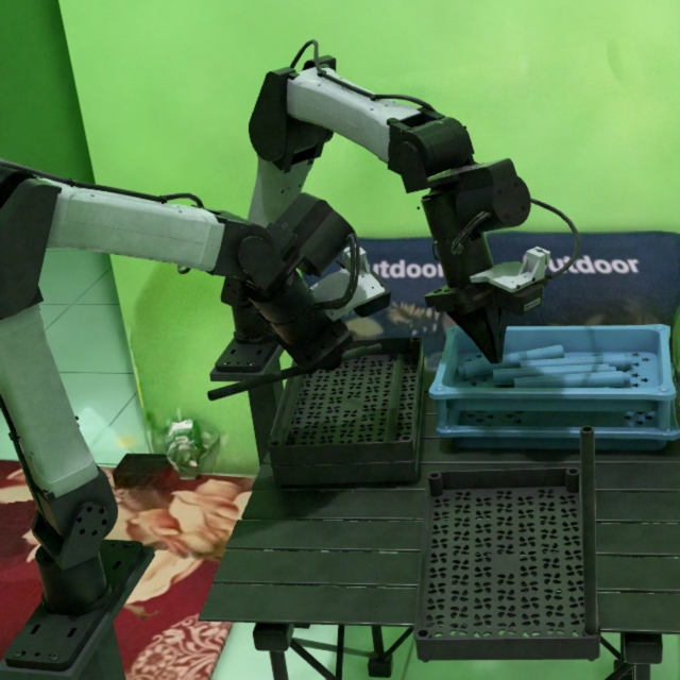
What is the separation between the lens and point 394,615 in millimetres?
1178

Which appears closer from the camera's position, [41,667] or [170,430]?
[41,667]

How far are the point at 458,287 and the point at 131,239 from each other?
0.400 m

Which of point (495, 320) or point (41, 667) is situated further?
point (495, 320)

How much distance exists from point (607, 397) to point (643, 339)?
0.570 feet

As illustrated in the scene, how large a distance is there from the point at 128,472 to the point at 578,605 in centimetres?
138.4

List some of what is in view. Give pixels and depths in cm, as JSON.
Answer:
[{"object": "crumpled wrapper", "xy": [194, 432], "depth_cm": 238.5}, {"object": "black tray", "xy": [497, 481], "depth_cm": 134.3}, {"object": "long black rod", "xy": [589, 567], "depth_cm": 105.0}]

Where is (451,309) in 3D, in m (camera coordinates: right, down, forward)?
(0.123, -0.034, 1.326)

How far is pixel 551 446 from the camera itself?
142.4 cm

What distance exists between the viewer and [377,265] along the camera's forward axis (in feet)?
6.957

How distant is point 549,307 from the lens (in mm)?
2074

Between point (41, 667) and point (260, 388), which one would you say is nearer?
point (41, 667)

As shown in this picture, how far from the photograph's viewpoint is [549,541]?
1.251 meters

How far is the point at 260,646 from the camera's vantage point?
1221 mm

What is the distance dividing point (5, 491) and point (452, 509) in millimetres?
1379

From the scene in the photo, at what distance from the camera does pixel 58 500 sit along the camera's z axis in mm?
1143

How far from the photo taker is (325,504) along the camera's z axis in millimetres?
1372

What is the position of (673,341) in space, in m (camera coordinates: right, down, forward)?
(0.575, 0.003, 2.062)
